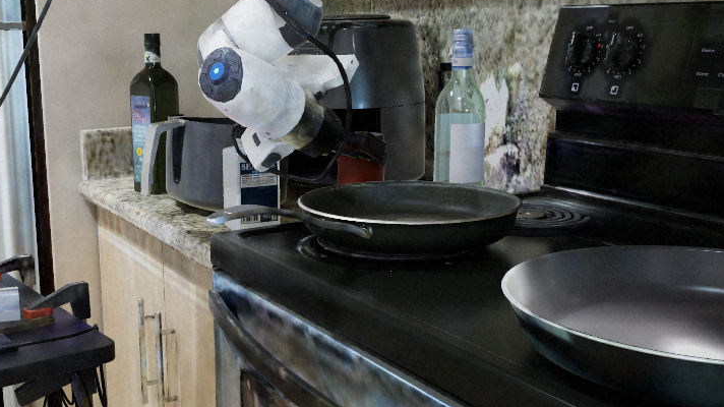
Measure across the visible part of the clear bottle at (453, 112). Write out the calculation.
Real size: about 7.5 cm
Endpoints: (435, 112), (485, 113)
Size in the image = sqrt((485 - 435)^2 + (113 - 112)^2) = 50 px
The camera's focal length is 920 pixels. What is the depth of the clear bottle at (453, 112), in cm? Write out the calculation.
Depth = focal length * real size / size in the image = 920 * 7.5 / 50 = 138.0 cm
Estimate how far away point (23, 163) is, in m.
1.95
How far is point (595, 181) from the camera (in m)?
1.35
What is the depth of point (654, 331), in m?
0.78
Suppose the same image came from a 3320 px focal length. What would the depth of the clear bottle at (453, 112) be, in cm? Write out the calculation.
Depth = focal length * real size / size in the image = 3320 * 7.5 / 50 = 498.0 cm
